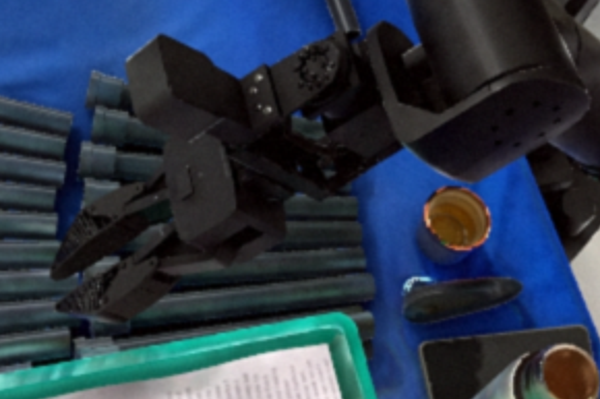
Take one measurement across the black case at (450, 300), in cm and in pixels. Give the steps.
Actual size ≈ 9.8 cm
Edges: (401, 300), (508, 300)
Size in pixels = 508 − 401 = 107 px
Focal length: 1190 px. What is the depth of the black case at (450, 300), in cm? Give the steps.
Depth = focal length × actual size / size in pixels = 1190 × 9.8 / 107 = 109.0 cm
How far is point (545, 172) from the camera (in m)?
1.67
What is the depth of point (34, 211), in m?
1.02
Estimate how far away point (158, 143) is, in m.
1.08
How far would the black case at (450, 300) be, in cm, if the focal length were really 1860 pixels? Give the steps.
Depth = focal length × actual size / size in pixels = 1860 × 9.8 / 107 = 170.4 cm
